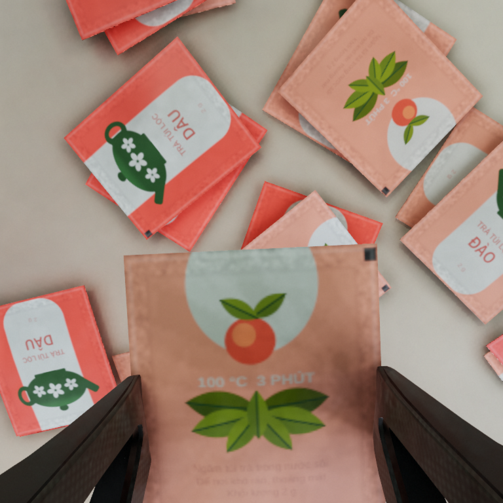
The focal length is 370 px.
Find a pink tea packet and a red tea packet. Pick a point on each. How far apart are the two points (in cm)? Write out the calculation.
Pink tea packet: pixel (356, 67), depth: about 17.4 cm
Red tea packet: pixel (159, 151), depth: about 18.2 cm
Difference in the image plane: about 10.2 cm
Depth difference = 18.2 - 17.4 = 0.8 cm
Straight-line distance = sqrt(difference in the image plane^2 + depth difference^2) = sqrt(10.2^2 + 0.8^2) = 10.2 cm
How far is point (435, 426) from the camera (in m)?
0.068
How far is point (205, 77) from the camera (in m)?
0.178
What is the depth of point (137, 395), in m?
0.091
